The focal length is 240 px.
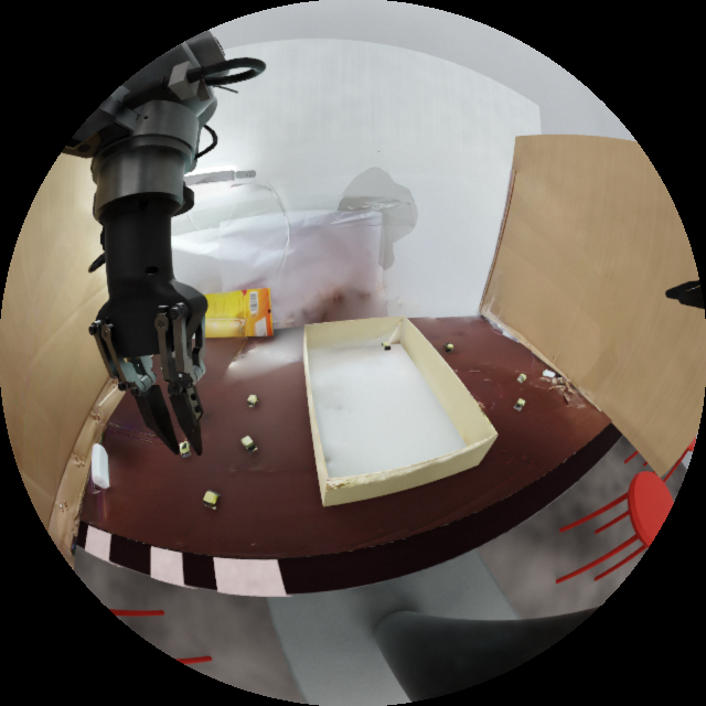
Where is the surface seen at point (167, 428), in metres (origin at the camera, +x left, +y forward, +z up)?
(0.146, 0.147, -0.059)

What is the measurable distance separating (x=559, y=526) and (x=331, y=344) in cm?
122.2

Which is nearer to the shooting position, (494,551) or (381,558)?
(381,558)

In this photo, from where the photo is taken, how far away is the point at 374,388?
0.31 meters

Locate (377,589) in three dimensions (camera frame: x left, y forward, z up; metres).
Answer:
(-0.060, 0.389, -0.570)

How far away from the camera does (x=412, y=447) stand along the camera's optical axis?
23.7 cm

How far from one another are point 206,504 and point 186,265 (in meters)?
0.38

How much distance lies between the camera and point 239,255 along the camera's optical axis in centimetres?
35.9

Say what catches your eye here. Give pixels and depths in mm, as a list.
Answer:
- translucent sheet [221,245]: 347 mm
- wall sheeting panel [352,261]: 423 mm
- yellow package [242,316]: 419 mm
- tray [418,414]: 277 mm

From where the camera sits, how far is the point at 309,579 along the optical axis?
130 millimetres

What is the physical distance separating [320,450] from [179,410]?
0.362ft

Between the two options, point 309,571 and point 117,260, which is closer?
point 117,260

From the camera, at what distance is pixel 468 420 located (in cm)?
23.4

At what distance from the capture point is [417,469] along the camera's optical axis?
0.17m

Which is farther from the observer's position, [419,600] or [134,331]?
[419,600]

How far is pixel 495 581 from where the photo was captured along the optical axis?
354 millimetres

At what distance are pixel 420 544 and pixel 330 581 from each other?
8.1 cm

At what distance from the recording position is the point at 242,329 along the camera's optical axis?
17.11 inches
